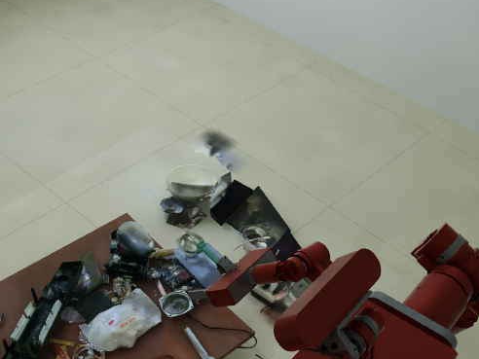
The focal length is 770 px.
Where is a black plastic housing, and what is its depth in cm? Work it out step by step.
Position in the image: (35, 341)
Opposite edges: (21, 317), (53, 332)
Apparent size = √((53 - 21)² + (332 - 317)²) = 35 px
Physical size ≈ 9.7 cm
Distance from the camera = focal length · physical size / apparent size = 770 · 9.7 / 35 = 213.4 cm
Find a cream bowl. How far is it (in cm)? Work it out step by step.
Position in the image: (189, 190)
Opposite edges: (166, 184), (215, 184)
Apparent size = 215 - 166 = 49 px
Physical size ≈ 17.1 cm
Distance from the camera = focal length · physical size / apparent size = 770 · 17.1 / 49 = 268.7 cm
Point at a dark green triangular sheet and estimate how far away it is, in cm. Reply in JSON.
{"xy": [87, 287], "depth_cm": 218.6}
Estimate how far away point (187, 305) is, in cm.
214.3
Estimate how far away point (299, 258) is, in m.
1.580
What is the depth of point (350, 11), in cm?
328.3
